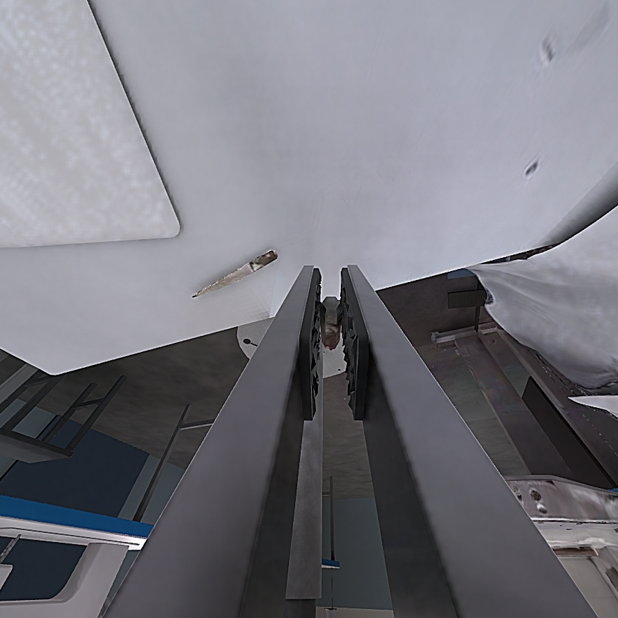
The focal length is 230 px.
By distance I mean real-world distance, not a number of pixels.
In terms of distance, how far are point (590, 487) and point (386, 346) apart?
2.076 ft

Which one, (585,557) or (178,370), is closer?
(585,557)

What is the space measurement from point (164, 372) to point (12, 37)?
1.816 m

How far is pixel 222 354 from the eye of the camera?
1451mm

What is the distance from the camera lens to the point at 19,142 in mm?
112

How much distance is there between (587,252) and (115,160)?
26.2 cm

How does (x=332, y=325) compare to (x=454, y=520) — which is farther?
(x=332, y=325)

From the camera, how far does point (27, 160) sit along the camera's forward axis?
117 mm

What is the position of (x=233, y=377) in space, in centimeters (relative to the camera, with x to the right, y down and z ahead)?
(-49.2, 45.1, 162.5)

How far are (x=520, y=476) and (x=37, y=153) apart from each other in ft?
2.262

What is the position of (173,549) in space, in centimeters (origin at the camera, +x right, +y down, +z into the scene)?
(-0.9, 1.7, 1.8)

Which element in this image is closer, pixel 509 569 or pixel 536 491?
pixel 509 569

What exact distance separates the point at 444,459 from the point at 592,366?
0.256m

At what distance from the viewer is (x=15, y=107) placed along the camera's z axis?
10.2 cm

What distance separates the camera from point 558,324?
0.170 meters

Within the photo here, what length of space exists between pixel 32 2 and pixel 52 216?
0.093 metres

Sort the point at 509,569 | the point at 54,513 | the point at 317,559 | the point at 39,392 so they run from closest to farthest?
the point at 509,569 → the point at 317,559 → the point at 54,513 → the point at 39,392

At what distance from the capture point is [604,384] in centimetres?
16.9

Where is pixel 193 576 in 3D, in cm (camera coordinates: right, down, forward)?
(-0.7, 1.8, 1.7)

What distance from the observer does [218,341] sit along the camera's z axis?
4.488ft

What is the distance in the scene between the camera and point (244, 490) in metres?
0.021

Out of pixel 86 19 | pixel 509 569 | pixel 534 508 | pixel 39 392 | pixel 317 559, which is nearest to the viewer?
pixel 509 569

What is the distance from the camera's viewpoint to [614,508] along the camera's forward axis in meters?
0.349
